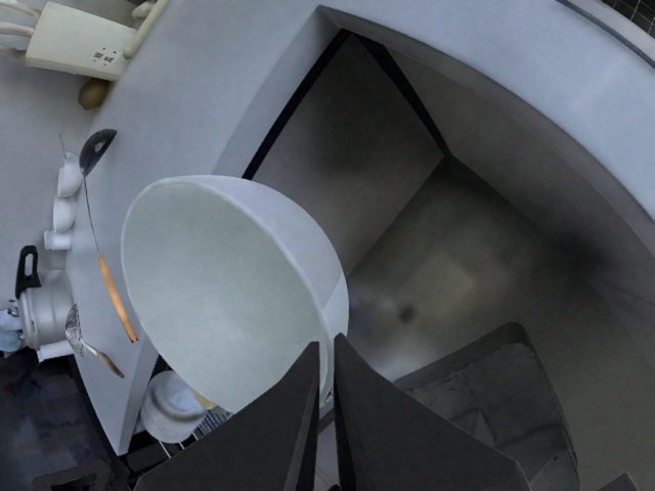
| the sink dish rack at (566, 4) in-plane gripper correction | right 152 mm, up 177 mm |
